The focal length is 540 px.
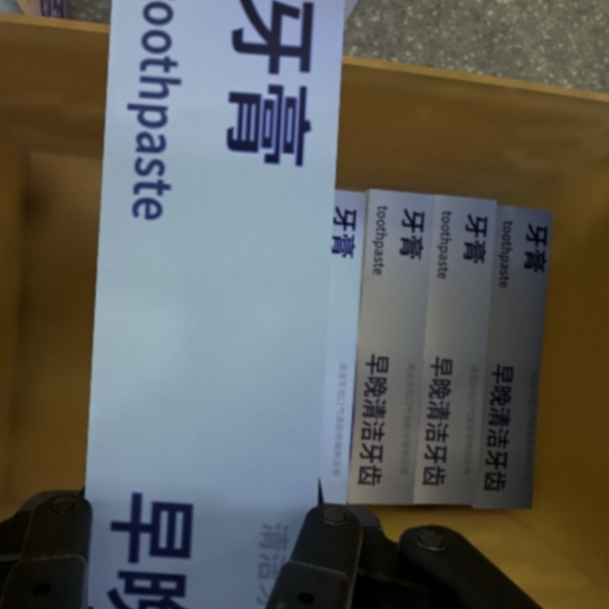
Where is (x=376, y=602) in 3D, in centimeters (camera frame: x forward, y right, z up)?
(10.6, 1.3, -5.7)

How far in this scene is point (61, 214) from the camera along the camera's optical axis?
47.1cm

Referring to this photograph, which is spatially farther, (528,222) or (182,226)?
(528,222)

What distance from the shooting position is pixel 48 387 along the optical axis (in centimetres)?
47.3

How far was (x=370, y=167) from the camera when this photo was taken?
17.31 inches

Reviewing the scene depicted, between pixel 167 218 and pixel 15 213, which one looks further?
pixel 15 213

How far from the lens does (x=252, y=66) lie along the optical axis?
0.11 metres

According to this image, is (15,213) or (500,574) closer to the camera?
(500,574)

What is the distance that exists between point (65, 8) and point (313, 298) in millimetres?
497

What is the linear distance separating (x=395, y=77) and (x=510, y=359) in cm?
24.3

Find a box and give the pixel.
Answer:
[386, 280]

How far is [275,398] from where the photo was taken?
115 mm

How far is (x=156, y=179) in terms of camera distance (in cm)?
11.2

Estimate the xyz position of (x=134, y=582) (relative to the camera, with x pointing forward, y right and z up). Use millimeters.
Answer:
(113, -36, -59)

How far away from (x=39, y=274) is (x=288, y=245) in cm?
42.4

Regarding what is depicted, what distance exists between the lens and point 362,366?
0.40 m

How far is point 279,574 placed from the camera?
88mm

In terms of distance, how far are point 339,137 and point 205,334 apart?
0.29 m
